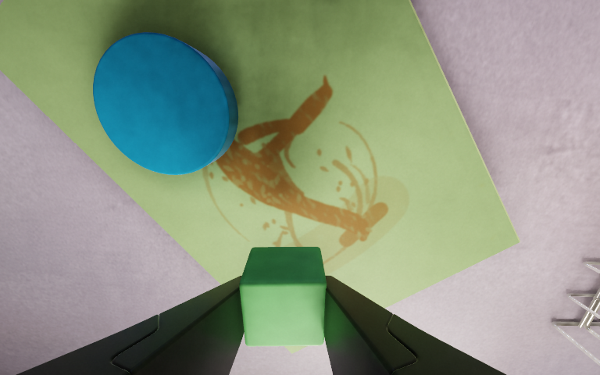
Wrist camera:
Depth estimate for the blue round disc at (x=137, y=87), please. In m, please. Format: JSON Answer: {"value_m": 0.085}
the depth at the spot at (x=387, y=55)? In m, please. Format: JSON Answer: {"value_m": 0.093}
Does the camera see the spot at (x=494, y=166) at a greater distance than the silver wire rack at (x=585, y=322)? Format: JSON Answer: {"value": false}
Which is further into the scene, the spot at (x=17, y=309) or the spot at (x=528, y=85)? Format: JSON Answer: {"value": "spot at (x=17, y=309)"}
